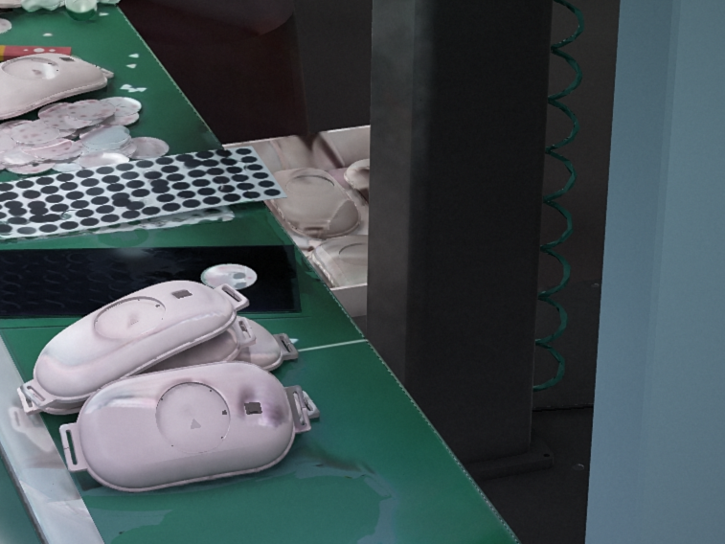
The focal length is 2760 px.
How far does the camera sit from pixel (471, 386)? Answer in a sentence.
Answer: The camera is 2.78 m from pixel (471, 386).
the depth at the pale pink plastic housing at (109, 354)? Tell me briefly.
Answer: About 2.22 m.
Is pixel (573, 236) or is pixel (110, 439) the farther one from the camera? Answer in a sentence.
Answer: The more distant is pixel (573, 236).
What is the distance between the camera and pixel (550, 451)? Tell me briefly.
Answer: 2.84 m from the camera.
